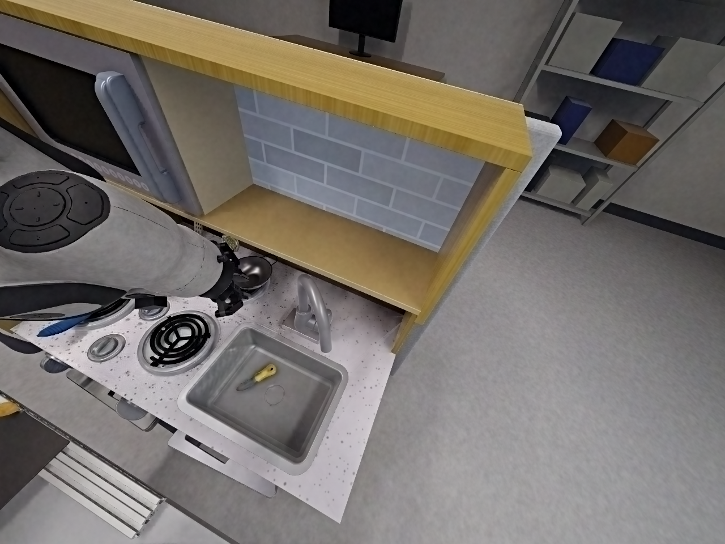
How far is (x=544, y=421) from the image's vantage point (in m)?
1.076

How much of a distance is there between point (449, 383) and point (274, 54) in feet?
4.056

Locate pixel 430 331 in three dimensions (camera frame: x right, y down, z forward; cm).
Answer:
(35.6, 31.1, 128.8)

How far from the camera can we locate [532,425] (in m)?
1.057

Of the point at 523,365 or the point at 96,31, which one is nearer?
the point at 96,31

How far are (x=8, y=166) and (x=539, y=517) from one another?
148.1 centimetres

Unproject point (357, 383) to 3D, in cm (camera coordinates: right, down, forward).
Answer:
(-1.1, 22.1, 48.7)

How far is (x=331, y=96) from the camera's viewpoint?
0.637 feet

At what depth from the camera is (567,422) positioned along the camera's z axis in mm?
1087

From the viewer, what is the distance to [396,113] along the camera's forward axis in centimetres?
19.0

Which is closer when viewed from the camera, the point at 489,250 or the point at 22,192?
the point at 22,192

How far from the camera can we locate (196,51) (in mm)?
224

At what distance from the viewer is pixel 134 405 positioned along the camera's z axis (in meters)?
0.446

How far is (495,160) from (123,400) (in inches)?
26.35

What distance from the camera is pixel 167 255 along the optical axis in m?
0.251

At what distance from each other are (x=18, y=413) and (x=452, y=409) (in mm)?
1190

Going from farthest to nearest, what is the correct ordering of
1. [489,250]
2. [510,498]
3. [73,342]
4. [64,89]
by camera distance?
[489,250]
[510,498]
[73,342]
[64,89]
